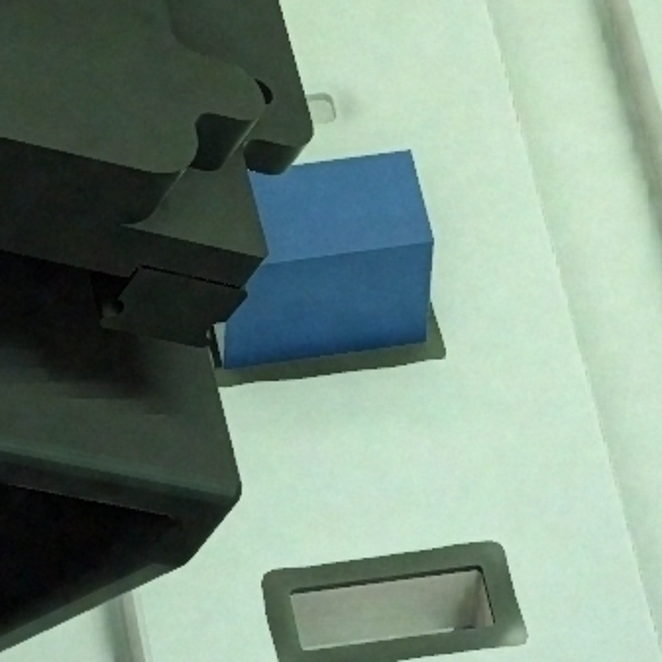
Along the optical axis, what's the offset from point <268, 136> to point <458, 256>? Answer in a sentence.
It's 6.1 inches deeper.

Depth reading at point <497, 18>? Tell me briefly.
21.2 inches or so.

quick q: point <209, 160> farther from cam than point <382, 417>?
no

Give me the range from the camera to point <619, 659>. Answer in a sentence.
It's roughly 18.8 inches from the lens.

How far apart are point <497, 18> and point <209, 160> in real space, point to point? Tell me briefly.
7.8 inches or so.

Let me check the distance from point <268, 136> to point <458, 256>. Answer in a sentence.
I get 6.2 inches.

